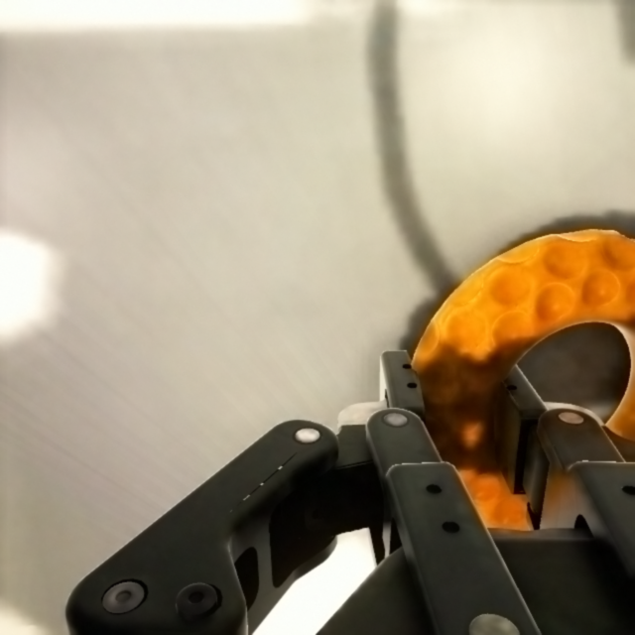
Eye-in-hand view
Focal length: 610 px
**Question:** How much distance separates the camera from the spot at pixel (471, 417), in m?
**Answer:** 0.148 m

**Question:** How much distance separates the camera from the spot at pixel (462, 540), in m?
**Answer:** 0.084 m

**Question:** How much distance separates the camera from the spot at pixel (216, 215), in m?
**Answer:** 0.166 m

**Question:** How much distance separates the camera from the spot at pixel (344, 443), in m?
**Answer:** 0.127 m

